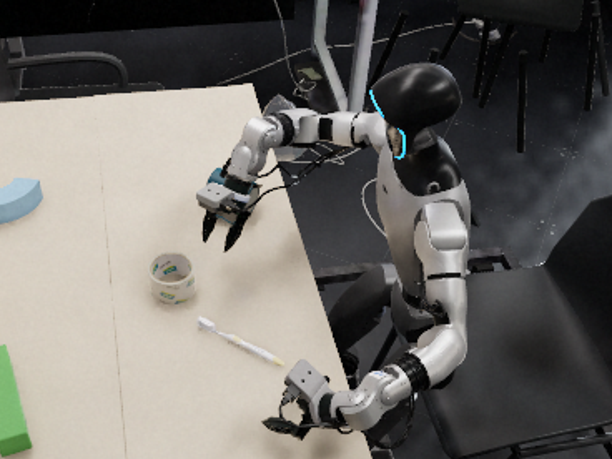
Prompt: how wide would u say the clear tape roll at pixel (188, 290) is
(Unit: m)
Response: 0.09 meters

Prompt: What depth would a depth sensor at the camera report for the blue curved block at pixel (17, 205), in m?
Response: 1.62 meters

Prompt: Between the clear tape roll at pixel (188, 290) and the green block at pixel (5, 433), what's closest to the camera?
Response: The green block

